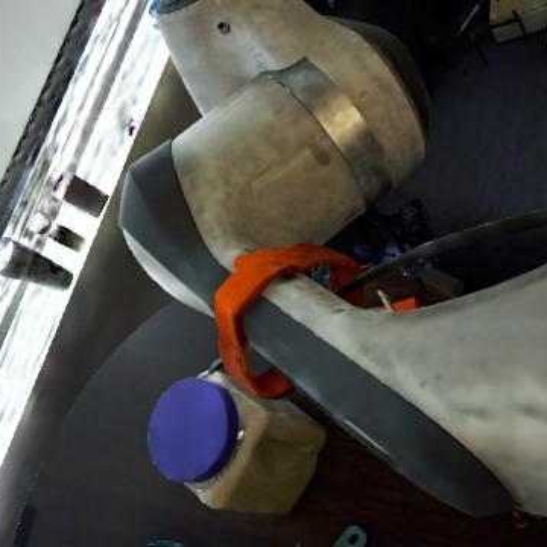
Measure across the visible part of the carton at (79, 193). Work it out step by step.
Real size: about 10.2 cm
Edges: (57, 182), (104, 207)
Apparent size = sqrt((104 - 57)^2 + (207 - 182)^2) = 53 px
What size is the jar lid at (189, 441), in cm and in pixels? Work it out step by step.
Real size: about 9.1 cm
Edges: (176, 481), (210, 380)
Apparent size = sqrt((210 - 176)^2 + (481 - 380)^2) = 107 px
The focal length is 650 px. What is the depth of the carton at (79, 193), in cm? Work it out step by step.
Depth = focal length * real size / apparent size = 650 * 10.2 / 53 = 125.1 cm
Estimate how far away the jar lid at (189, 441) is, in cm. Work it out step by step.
Depth = focal length * real size / apparent size = 650 * 9.1 / 107 = 55.3 cm
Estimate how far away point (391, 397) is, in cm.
21.6
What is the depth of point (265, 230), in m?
0.32
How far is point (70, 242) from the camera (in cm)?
128.0
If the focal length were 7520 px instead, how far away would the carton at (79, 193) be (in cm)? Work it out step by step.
Depth = focal length * real size / apparent size = 7520 * 10.2 / 53 = 1447.2 cm
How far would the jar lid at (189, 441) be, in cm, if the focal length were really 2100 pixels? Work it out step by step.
Depth = focal length * real size / apparent size = 2100 * 9.1 / 107 = 178.6 cm
